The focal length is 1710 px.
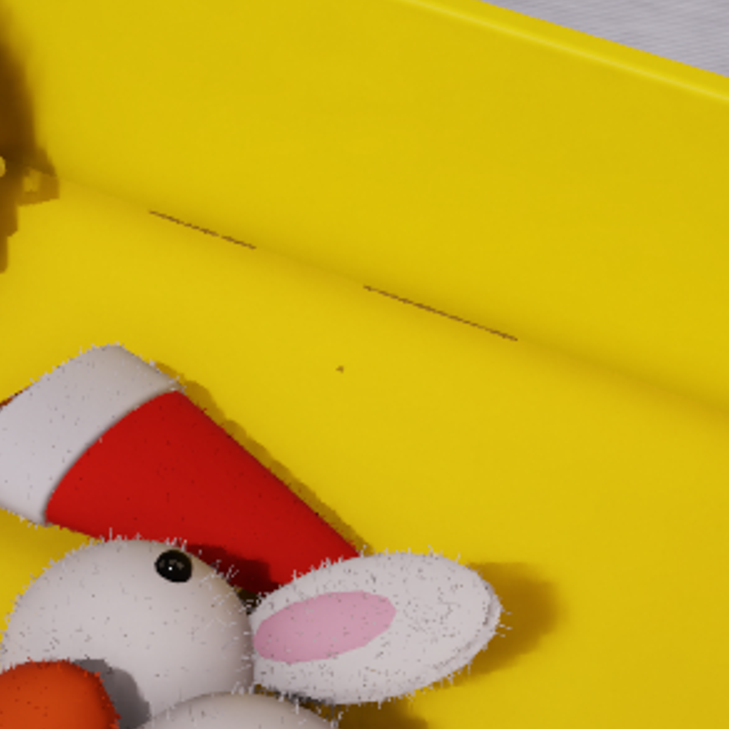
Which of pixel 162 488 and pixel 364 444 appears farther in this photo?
pixel 364 444

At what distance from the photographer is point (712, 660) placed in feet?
0.766

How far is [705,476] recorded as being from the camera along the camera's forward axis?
25.9cm

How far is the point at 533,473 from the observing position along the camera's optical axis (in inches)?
10.08

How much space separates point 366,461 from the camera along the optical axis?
25.5 cm

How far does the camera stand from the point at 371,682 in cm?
19.5

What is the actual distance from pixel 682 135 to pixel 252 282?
0.077 m

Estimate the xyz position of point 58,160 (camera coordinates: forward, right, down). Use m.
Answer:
(0.294, -0.052, -0.035)

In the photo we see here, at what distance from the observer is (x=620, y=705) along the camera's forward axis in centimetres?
22.7

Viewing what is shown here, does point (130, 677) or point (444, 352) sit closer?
point (130, 677)

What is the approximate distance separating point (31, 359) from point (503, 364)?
7.4cm

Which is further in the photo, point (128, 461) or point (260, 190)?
point (260, 190)

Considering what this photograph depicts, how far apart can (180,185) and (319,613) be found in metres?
0.108

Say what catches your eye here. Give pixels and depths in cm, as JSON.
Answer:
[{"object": "white rabbit hair clip", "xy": [175, 727], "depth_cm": 18.3}]

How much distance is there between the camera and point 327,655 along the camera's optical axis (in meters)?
0.197

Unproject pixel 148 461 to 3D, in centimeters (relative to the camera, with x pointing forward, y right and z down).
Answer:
(23.0, -2.9, 1.3)

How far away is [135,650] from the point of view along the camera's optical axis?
190mm

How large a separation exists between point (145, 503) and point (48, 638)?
0.037 metres
